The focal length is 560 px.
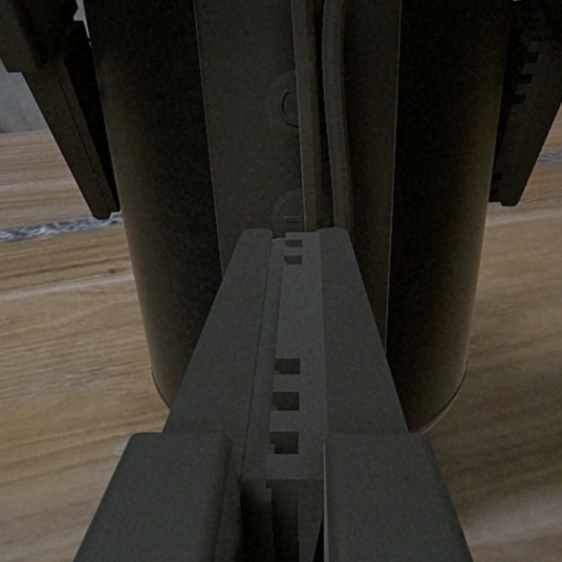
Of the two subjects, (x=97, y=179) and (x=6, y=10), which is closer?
(x=6, y=10)

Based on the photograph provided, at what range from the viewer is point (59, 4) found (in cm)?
9.9

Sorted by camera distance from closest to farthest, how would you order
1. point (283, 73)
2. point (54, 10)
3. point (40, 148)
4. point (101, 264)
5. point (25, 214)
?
1. point (283, 73)
2. point (54, 10)
3. point (101, 264)
4. point (25, 214)
5. point (40, 148)

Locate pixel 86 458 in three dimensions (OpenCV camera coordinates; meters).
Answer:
(-0.062, 0.056, 0.180)

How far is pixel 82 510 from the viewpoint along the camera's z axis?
0.535 feet

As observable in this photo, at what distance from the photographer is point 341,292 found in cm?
5.4

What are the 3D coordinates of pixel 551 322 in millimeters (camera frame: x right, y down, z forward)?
(113, 17, 231)

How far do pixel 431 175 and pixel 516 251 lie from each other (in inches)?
8.69

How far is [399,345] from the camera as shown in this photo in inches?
4.01

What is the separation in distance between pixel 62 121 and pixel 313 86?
0.186 feet

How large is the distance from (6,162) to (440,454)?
430mm

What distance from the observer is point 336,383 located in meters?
0.043

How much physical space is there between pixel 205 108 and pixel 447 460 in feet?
0.447

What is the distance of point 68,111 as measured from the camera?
103 mm

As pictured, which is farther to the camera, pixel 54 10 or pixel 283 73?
pixel 54 10

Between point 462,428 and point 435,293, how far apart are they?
9.8 cm

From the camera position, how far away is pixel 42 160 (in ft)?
1.533

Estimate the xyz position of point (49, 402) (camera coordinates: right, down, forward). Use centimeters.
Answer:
(-8.3, 4.4, 20.4)

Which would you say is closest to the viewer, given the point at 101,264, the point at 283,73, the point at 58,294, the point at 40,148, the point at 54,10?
the point at 283,73

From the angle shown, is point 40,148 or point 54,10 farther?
point 40,148

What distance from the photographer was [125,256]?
0.993 feet

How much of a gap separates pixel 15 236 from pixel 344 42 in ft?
1.010

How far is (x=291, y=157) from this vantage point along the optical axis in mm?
81
